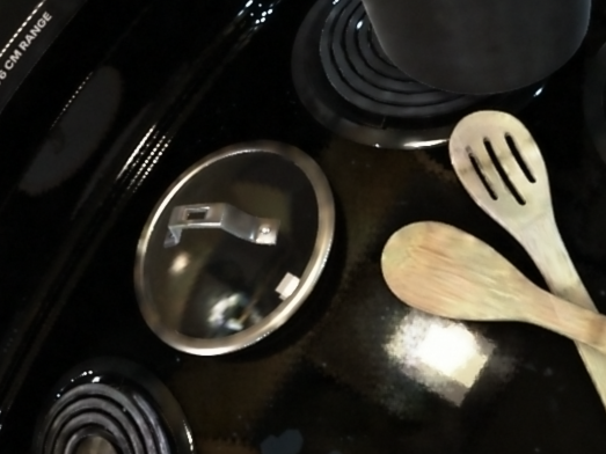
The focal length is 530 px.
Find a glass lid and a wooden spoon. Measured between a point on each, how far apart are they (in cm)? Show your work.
Glass lid: pixel (269, 203), depth ≈ 37.4 cm
Wooden spoon: pixel (473, 273), depth ≈ 32.5 cm
Offset across the image ≈ 14.6 cm
Depth offset = 37.4 - 32.5 = 4.9 cm
Total distance = √(offset across the image² + depth offset²) = √(14.6² + 4.9²) = 15.4 cm
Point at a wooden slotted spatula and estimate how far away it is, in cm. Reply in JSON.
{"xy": [539, 225], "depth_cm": 32.8}
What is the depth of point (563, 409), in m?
0.293
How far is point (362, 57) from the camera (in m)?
0.477
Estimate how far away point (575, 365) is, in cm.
30.0
